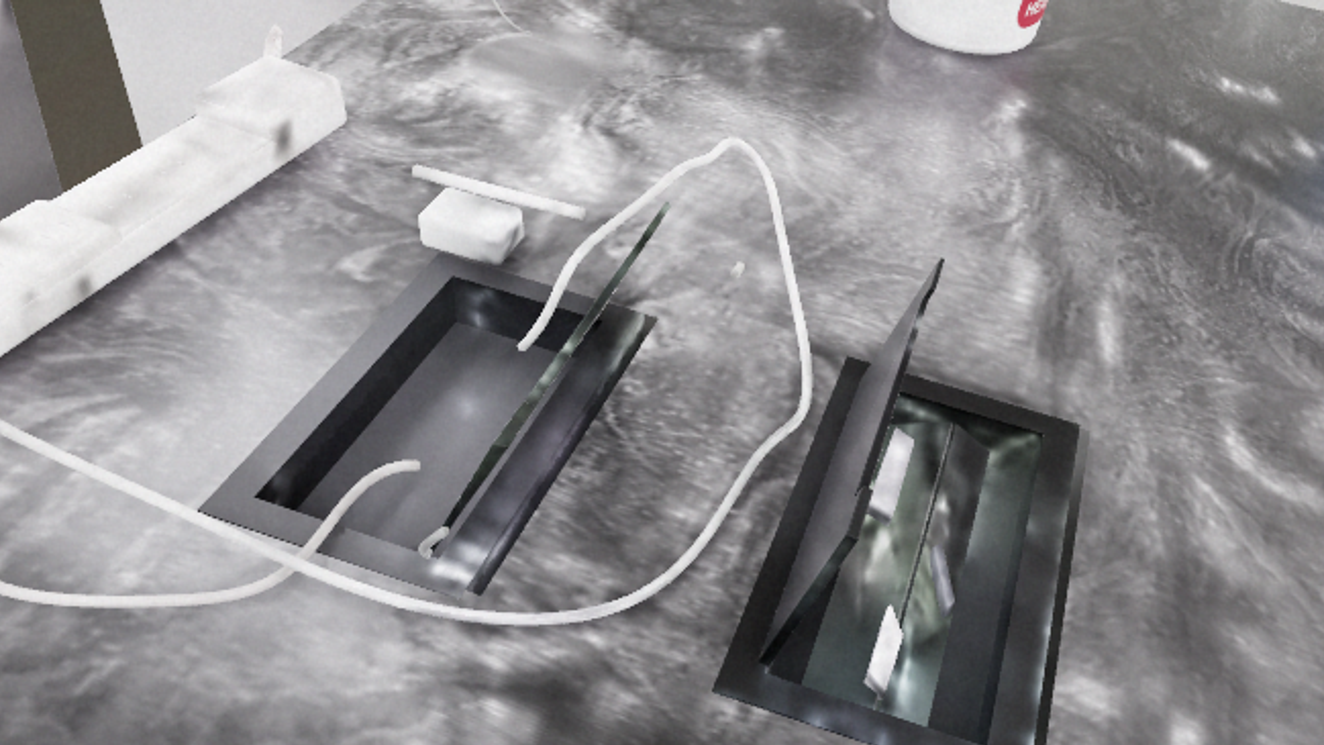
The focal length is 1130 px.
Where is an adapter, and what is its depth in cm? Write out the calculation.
Pixel: (476, 239)
Edge pixels: (422, 212), (519, 240)
Size in pixels = √((519 − 422)² + (240 − 212)²) = 101 px
Physical size ≈ 5.5 cm
Distance = focal length × physical size ÷ size in pixels = 1130 × 5.5 ÷ 101 = 61.5 cm
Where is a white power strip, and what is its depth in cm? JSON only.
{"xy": [109, 207], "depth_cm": 60.6}
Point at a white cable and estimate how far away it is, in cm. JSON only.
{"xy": [235, 535], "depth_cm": 45.2}
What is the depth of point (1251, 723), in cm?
47.8
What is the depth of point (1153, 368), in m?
0.645
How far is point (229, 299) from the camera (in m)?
0.597
